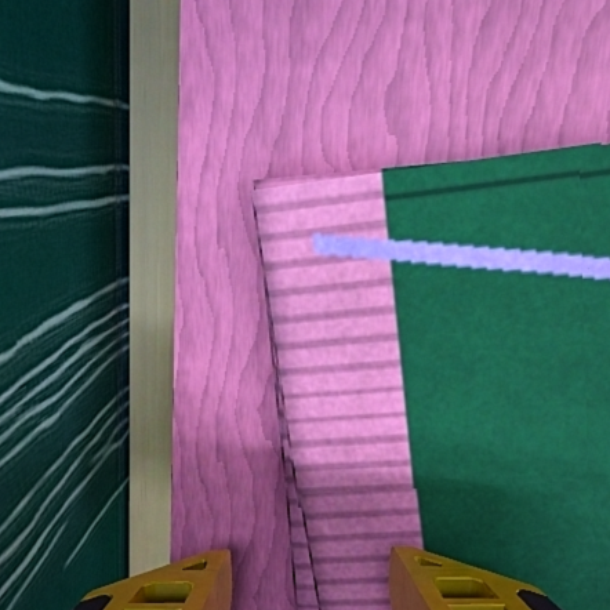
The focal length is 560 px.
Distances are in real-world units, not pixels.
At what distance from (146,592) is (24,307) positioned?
0.093 metres

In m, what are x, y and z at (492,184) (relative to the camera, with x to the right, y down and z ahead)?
(0.043, -0.028, 0.129)

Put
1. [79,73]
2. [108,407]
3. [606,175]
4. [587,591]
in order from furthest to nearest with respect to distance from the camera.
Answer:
1. [108,407]
2. [79,73]
3. [587,591]
4. [606,175]

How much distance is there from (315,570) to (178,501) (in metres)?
0.046

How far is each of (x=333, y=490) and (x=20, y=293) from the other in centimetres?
10.8

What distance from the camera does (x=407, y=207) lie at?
0.435 ft

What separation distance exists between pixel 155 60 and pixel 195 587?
0.179 metres

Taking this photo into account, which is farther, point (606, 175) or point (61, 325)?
point (61, 325)

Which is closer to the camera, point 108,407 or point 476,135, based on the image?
point 476,135

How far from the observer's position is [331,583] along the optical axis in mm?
160

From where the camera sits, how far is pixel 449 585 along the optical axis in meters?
0.124

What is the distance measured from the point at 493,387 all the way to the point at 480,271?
0.097 ft

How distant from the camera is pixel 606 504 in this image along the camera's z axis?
14.4 centimetres

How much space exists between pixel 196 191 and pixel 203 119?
0.060 ft

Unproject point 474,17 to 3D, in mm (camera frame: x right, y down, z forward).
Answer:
(39, -66, 129)

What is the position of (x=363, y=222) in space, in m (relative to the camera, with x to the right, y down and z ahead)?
(0.014, -0.020, 0.135)

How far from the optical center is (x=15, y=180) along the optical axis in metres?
0.160

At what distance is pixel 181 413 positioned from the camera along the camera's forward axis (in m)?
0.164

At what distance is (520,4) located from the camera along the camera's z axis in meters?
0.127

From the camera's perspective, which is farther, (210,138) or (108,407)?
(108,407)

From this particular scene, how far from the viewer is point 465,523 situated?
0.493 feet

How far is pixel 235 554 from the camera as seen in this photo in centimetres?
17.3

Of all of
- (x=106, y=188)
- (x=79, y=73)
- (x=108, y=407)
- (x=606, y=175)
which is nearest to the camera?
(x=606, y=175)
